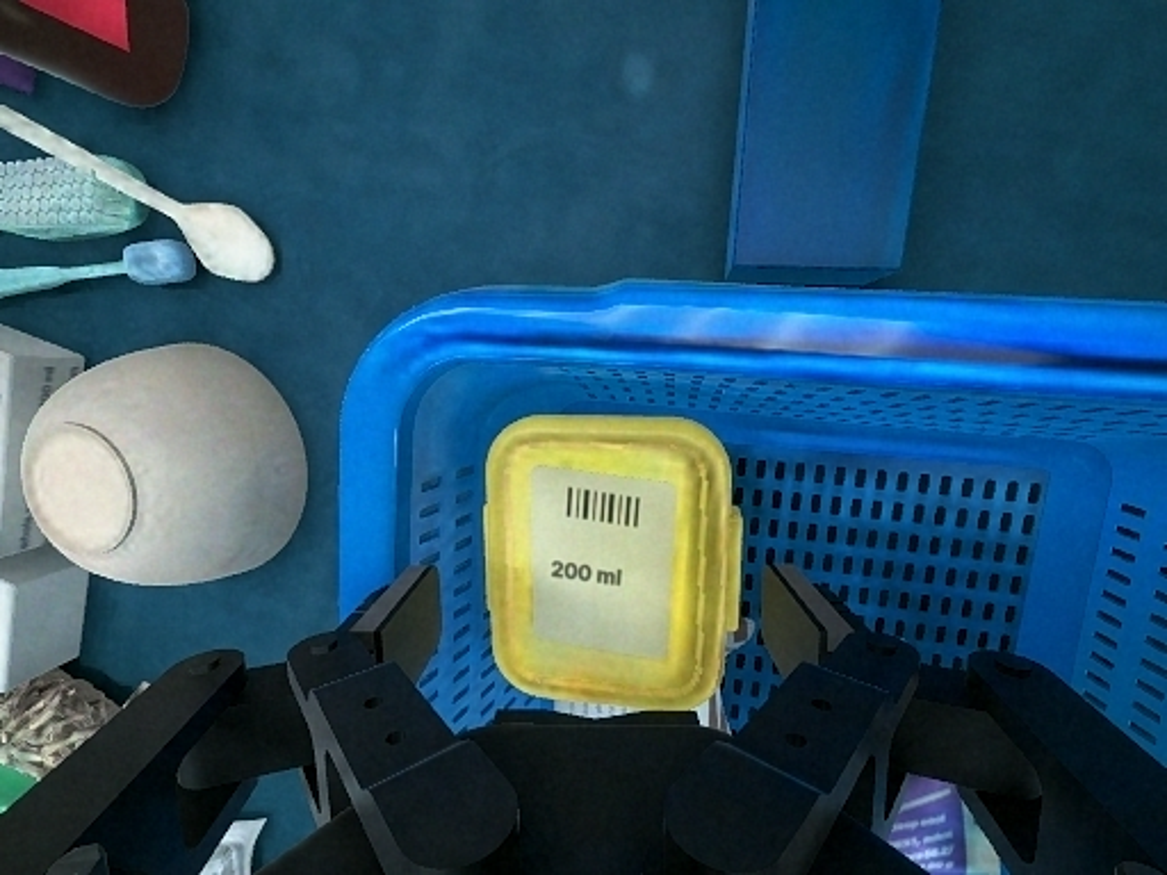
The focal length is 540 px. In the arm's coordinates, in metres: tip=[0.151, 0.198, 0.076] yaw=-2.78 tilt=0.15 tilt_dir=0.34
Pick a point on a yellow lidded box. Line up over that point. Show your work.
Yellow lidded box: pixel (586, 609)
Spot straight below the gripper: (606, 570)
Offset right in the picture ~ -0.006 m
Offset up in the picture ~ -0.014 m
Picture right, in the arm's axes = (cos(yaw), sin(yaw)) = (cos(-2.78), sin(-2.78)) = (-0.935, -0.354)
Picture up, in the arm's axes = (-sin(yaw), cos(yaw)) = (0.354, -0.935)
Move = offset right * picture right + offset up * picture up = -0.006 * (-0.935, -0.354) + (-0.014) * (0.354, -0.935) = (0.001, 0.015) m
Target = tip + move = (0.151, 0.198) + (0.001, 0.015) = (0.152, 0.213) m
Length of the move = sqrt(0.001**2 + 0.015**2) = 0.015 m
Lined up already (within 0.02 m)? 0.015 < 0.02, so yes
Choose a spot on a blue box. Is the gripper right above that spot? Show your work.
Blue box: pixel (798, 208)
Spot straight below the gripper: (606, 570)
Offset right in the picture ~ 0.057 m
Offset up in the picture ~ 0.108 m
Picture right, in the arm's axes = (cos(yaw), sin(yaw)) = (cos(-2.78), sin(-2.78)) = (-0.935, -0.354)
Picture up, in the arm's axes = (-sin(yaw), cos(yaw)) = (0.354, -0.935)
Move = offset right * picture right + offset up * picture up = 0.057 * (-0.935, -0.354) + 0.108 * (0.354, -0.935) = (-0.015, -0.121) m
Target = tip + move = (0.151, 0.198) + (-0.015, -0.121) = (0.136, 0.077) m
Length of the move = sqrt((-0.015)**2 + (-0.121)**2) = 0.122 m
Lined up (within 0.02 m)? 0.122 >= 0.02, so no
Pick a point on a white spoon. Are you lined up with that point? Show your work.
White spoon: pixel (226, 247)
Spot straight below the gripper: (606, 570)
Offset right in the picture ~ -0.185 m
Offset up in the picture ~ 0.116 m
Picture right, in the arm's axes = (cos(yaw), sin(yaw)) = (cos(-2.78), sin(-2.78)) = (-0.935, -0.354)
Picture up, in the arm's axes = (-sin(yaw), cos(yaw)) = (0.354, -0.935)
Move = offset right * picture right + offset up * picture up = -0.185 * (-0.935, -0.354) + 0.116 * (0.354, -0.935) = (0.214, -0.043) m
Target = tip + move = (0.151, 0.198) + (0.214, -0.043) = (0.365, 0.155) m
Length of the move = sqrt(0.214**2 + (-0.043)**2) = 0.218 m
Lined up (within 0.02 m)? 0.218 >= 0.02, so no
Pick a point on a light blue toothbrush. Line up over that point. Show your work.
Light blue toothbrush: pixel (46, 279)
Spot straight below the gripper: (606, 570)
Offset right in the picture ~ -0.277 m
Offset up in the picture ~ 0.105 m
Picture right, in the arm's axes = (cos(yaw), sin(yaw)) = (cos(-2.78), sin(-2.78)) = (-0.935, -0.354)
Picture up, in the arm's axes = (-sin(yaw), cos(yaw)) = (0.354, -0.935)
Move = offset right * picture right + offset up * picture up = -0.277 * (-0.935, -0.354) + 0.105 * (0.354, -0.935) = (0.296, 0.000) m
Target = tip + move = (0.151, 0.198) + (0.296, 0.000) = (0.447, 0.198) m
Length of the move = sqrt(0.296**2 + 0.000**2) = 0.296 m
Lined up already (within 0.02 m)? 0.296 >= 0.02, so no
